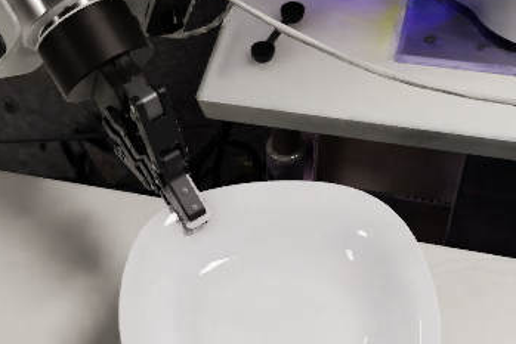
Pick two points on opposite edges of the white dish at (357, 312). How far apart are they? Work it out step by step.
Actual span ≈ 21.0 cm
Edges: (118, 324), (437, 305)
Apparent span = √((437 - 118)² + (324 - 305)²) = 320 px
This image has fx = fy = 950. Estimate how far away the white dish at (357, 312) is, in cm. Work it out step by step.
Distance = focal length · actual span / apparent span = 950 · 21.0 / 320 = 62.3 cm
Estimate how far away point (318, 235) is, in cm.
69.0
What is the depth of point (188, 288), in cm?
68.6
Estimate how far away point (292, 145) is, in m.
0.940
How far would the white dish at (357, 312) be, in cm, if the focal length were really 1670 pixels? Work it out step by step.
Distance = focal length · actual span / apparent span = 1670 · 21.0 / 320 = 109.6 cm
